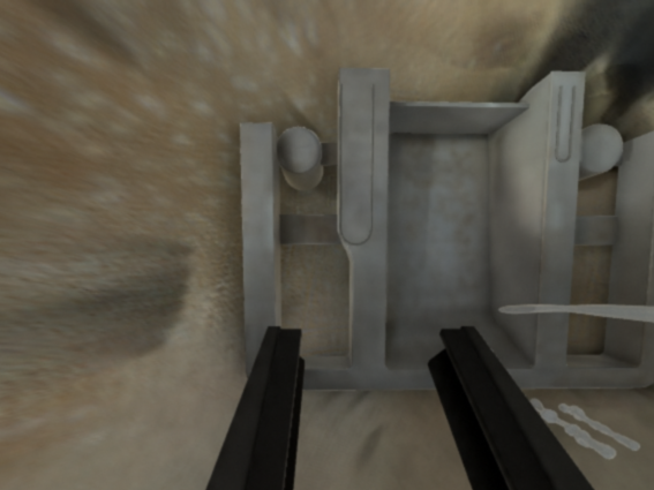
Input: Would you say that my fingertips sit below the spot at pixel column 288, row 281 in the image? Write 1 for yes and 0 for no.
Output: 1
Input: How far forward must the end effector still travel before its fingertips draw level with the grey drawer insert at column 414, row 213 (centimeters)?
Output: 9.0
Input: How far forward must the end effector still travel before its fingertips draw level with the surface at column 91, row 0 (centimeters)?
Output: 6.9
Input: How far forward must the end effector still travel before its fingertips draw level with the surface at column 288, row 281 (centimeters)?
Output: 7.3
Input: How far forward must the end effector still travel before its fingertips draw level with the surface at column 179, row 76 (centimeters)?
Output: 8.7
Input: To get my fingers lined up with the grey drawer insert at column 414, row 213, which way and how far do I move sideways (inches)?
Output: right by 1.6
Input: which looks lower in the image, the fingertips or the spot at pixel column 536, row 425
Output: the spot at pixel column 536, row 425
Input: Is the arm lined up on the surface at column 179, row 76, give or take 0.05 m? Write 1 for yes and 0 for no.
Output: 0
